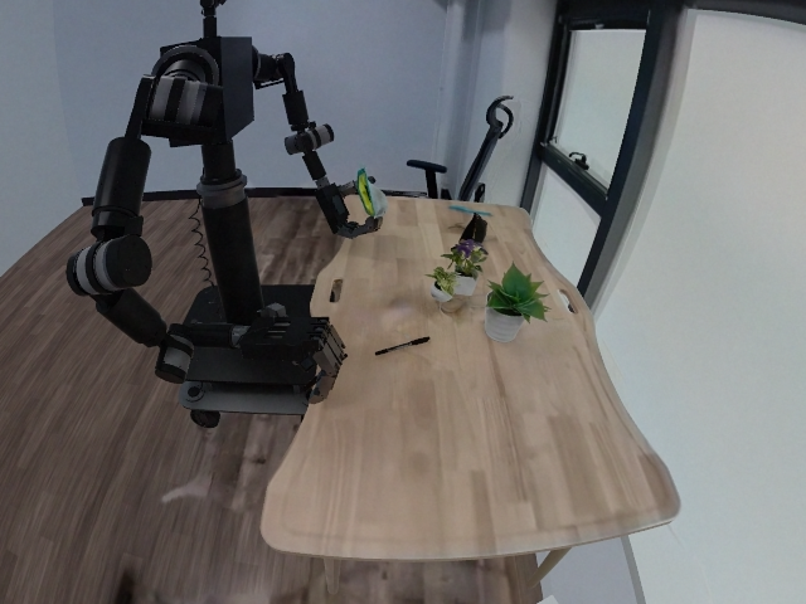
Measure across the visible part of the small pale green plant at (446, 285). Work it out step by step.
Real size ≈ 9.5 cm
Edge pixels: (440, 266), (450, 298)
Size in the image = sqrt((450 - 440)^2 + (298 - 266)^2) = 34 px
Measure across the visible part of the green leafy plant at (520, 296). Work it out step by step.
Real size ≈ 15.6 cm
Edge pixels: (485, 315), (541, 285)
Size in the image = sqrt((541 - 485)^2 + (315 - 285)^2) = 64 px
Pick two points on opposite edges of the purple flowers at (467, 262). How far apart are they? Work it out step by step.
Real size ≈ 12.2 cm
Edge pixels: (460, 242), (476, 284)
Size in the image = sqrt((476 - 460)^2 + (284 - 242)^2) = 45 px
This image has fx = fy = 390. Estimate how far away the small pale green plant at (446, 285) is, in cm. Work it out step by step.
Distance = focal length * real size / size in the image = 390 * 9.5 / 34 = 109.0 cm
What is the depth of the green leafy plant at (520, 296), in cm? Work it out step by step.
Distance = focal length * real size / size in the image = 390 * 15.6 / 64 = 95.1 cm
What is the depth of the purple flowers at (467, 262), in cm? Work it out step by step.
Distance = focal length * real size / size in the image = 390 * 12.2 / 45 = 105.7 cm
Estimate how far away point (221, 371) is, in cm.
123.5
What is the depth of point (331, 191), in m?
1.195
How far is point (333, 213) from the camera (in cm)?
117.3
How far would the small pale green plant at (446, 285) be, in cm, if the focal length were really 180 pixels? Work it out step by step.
Distance = focal length * real size / size in the image = 180 * 9.5 / 34 = 50.3 cm
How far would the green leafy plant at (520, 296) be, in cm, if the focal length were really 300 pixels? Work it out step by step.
Distance = focal length * real size / size in the image = 300 * 15.6 / 64 = 73.1 cm
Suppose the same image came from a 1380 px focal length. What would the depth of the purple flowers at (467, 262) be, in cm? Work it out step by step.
Distance = focal length * real size / size in the image = 1380 * 12.2 / 45 = 374.1 cm
